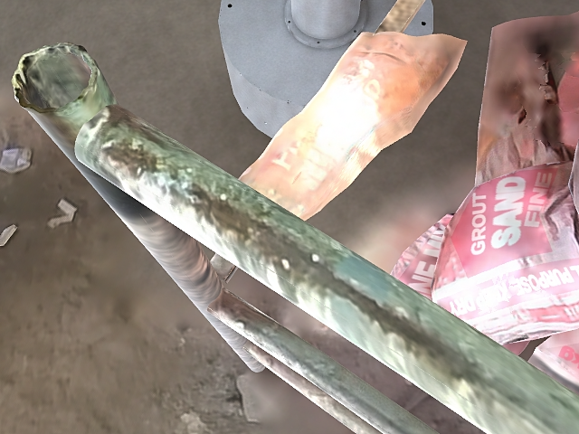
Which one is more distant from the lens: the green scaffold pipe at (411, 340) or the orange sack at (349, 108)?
the orange sack
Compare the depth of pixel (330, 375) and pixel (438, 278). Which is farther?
pixel (438, 278)
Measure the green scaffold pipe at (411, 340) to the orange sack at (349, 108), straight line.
roughly 52.5 centimeters
